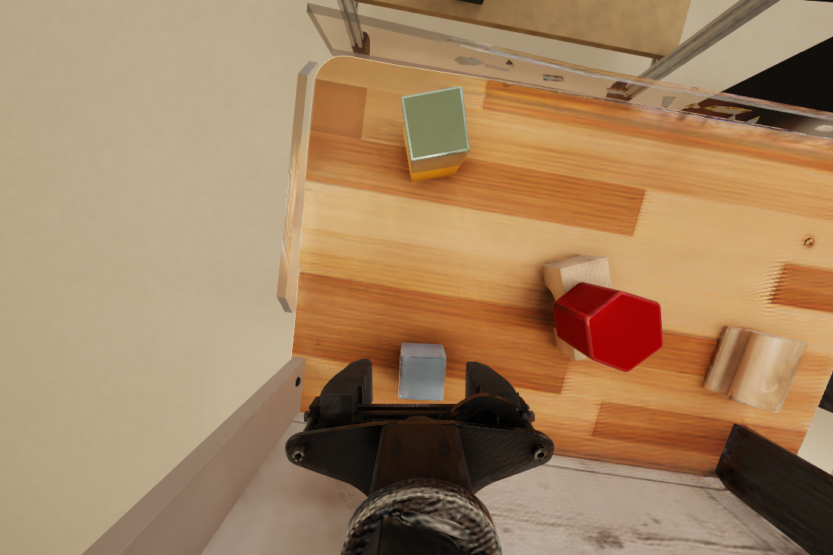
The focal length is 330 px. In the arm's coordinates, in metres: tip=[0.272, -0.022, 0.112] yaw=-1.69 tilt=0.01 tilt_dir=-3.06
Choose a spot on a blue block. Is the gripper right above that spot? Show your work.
Blue block: pixel (419, 376)
Going straight down, the gripper lands at: (418, 367)
Error right in the picture ≈ 0.001 m
Error up in the picture ≈ -0.007 m
Picture right, in the arm's axes = (cos(yaw), sin(yaw)) = (cos(-1.69), sin(-1.69)) = (-0.119, -0.993)
Picture up, in the arm's axes = (-sin(yaw), cos(yaw)) = (0.993, -0.119)
Move = error right * picture right + error up * picture up = 0.001 * (-0.119, -0.993) + (-0.007) * (0.993, -0.119) = (-0.007, 0.000) m
Goal = tip + move = (0.272, -0.022) + (-0.007, 0.000) = (0.265, -0.022) m
Length of the move = sqrt((-0.007)^2 + 0.000^2) = 0.007 m
Lined up (within 0.02 m)? 0.007 < 0.02, so yes
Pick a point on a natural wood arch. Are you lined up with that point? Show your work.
Natural wood arch: pixel (553, 279)
Going straight down, the gripper lands at: (418, 367)
Error right in the picture ≈ 0.087 m
Error up in the picture ≈ 0.055 m
Picture right, in the arm's axes = (cos(yaw), sin(yaw)) = (cos(-1.69), sin(-1.69)) = (-0.119, -0.993)
Picture up, in the arm's axes = (-sin(yaw), cos(yaw)) = (0.993, -0.119)
Move = error right * picture right + error up * picture up = 0.087 * (-0.119, -0.993) + 0.055 * (0.993, -0.119) = (0.044, -0.093) m
Goal = tip + move = (0.272, -0.022) + (0.044, -0.093) = (0.316, -0.115) m
Length of the move = sqrt(0.044^2 + (-0.093)^2) = 0.103 m
Lined up (within 0.02 m)? 0.103 >= 0.02, so no
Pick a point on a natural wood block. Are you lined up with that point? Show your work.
Natural wood block: pixel (770, 370)
Going straight down, the gripper lands at: (418, 367)
Error right in the picture ≈ 0.225 m
Error up in the picture ≈ -0.003 m
Picture right, in the arm's axes = (cos(yaw), sin(yaw)) = (cos(-1.69), sin(-1.69)) = (-0.119, -0.993)
Picture up, in the arm's axes = (-sin(yaw), cos(yaw)) = (0.993, -0.119)
Move = error right * picture right + error up * picture up = 0.225 * (-0.119, -0.993) + (-0.003) * (0.993, -0.119) = (-0.030, -0.223) m
Goal = tip + move = (0.272, -0.022) + (-0.030, -0.223) = (0.242, -0.245) m
Length of the move = sqrt((-0.030)^2 + (-0.223)^2) = 0.225 m
Lined up (within 0.02 m)? 0.225 >= 0.02, so no
